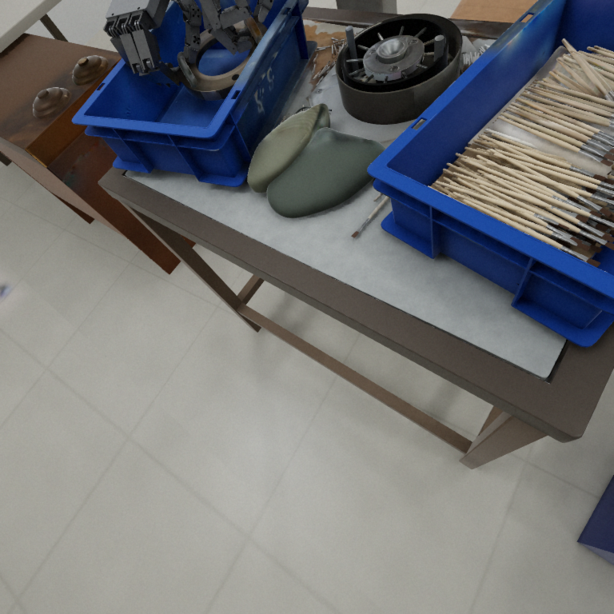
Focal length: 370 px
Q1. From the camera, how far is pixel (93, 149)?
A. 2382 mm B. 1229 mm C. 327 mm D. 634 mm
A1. B

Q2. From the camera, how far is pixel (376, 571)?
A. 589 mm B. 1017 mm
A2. B

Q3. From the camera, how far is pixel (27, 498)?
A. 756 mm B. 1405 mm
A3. B

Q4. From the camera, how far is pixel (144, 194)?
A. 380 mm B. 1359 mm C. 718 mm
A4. C

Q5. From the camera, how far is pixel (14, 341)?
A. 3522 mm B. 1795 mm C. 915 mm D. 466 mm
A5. B

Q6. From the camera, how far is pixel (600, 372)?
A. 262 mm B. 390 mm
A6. B

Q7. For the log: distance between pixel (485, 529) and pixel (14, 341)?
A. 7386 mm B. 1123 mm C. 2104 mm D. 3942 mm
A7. C

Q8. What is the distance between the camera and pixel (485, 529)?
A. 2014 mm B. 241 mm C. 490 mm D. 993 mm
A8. D

